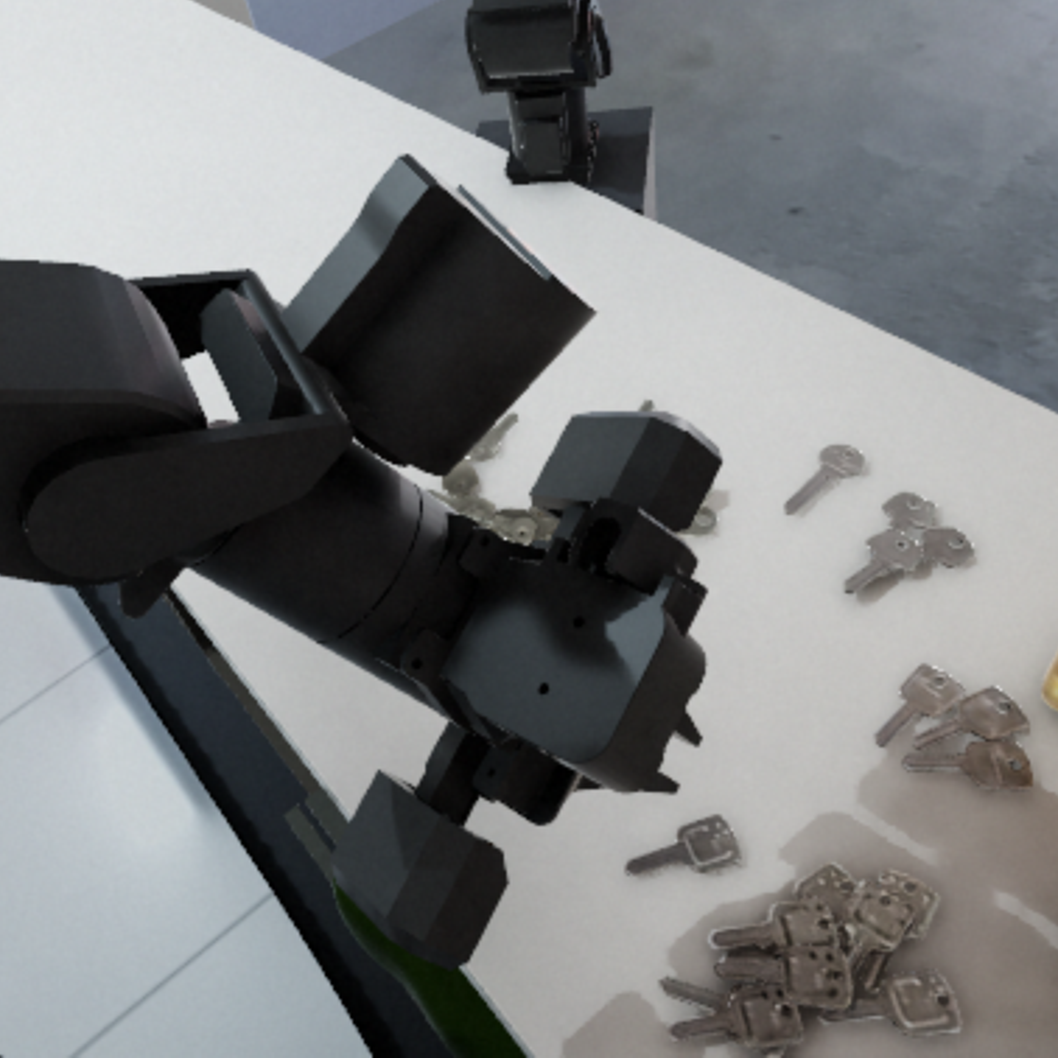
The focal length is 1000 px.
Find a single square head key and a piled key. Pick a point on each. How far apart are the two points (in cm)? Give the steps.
Single square head key: at (703, 849), depth: about 40.2 cm
Piled key: at (925, 1011), depth: about 35.0 cm
Offset across the image: about 7.3 cm
Depth offset = 40.2 - 35.0 = 5.2 cm
Straight-line distance = sqrt(offset across the image^2 + depth offset^2) = sqrt(7.3^2 + 5.2^2) = 9.0 cm
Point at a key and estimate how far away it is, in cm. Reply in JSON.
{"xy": [880, 561], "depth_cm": 46.8}
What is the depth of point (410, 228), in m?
0.238
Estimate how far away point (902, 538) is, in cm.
47.4
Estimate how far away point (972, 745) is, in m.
0.407
